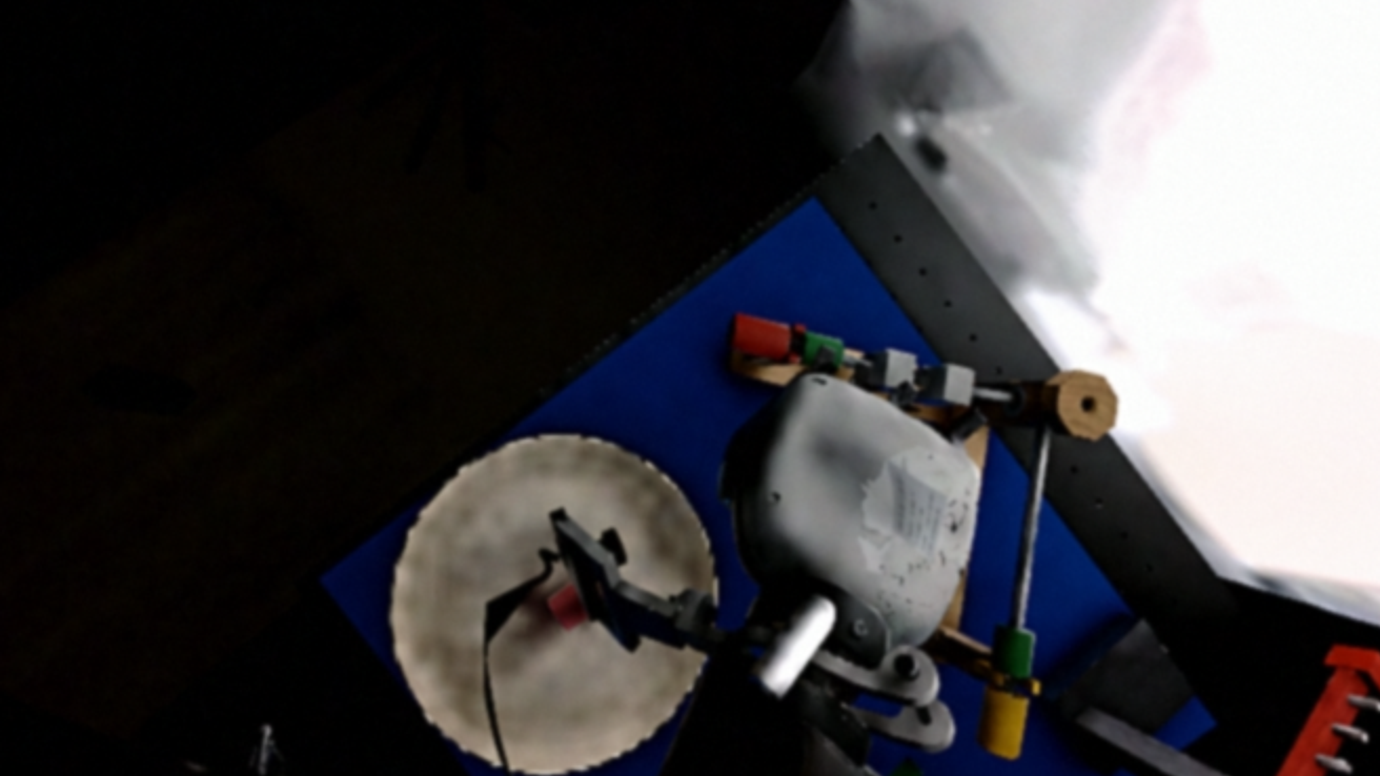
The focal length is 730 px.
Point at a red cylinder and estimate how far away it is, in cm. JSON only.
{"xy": [752, 331], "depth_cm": 41.1}
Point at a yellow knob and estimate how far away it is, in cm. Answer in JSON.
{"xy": [1002, 718], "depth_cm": 39.5}
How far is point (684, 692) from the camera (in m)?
0.443
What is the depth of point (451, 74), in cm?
110.5
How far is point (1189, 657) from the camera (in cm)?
52.3
